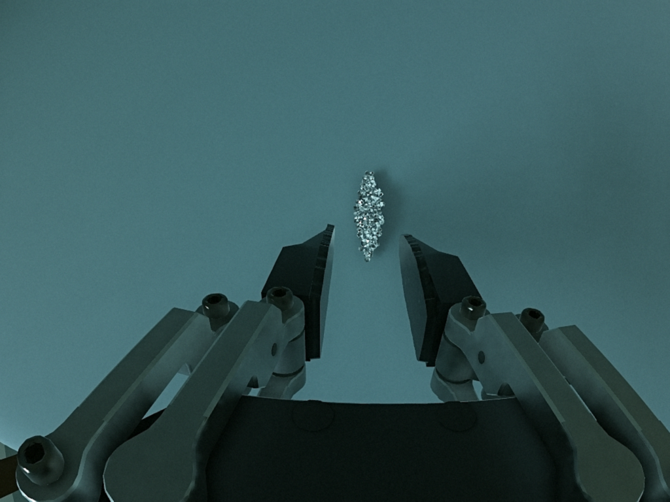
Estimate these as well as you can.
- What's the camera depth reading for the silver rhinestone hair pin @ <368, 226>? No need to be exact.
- about 16 centimetres
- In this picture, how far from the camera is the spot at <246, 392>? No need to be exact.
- about 7 centimetres
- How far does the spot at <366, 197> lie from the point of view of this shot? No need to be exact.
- about 16 centimetres
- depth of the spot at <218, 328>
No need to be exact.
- about 6 centimetres
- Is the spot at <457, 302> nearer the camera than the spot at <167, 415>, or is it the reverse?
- the spot at <167, 415>
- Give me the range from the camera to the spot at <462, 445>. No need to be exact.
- about 4 centimetres
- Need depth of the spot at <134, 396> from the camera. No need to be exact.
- about 4 centimetres
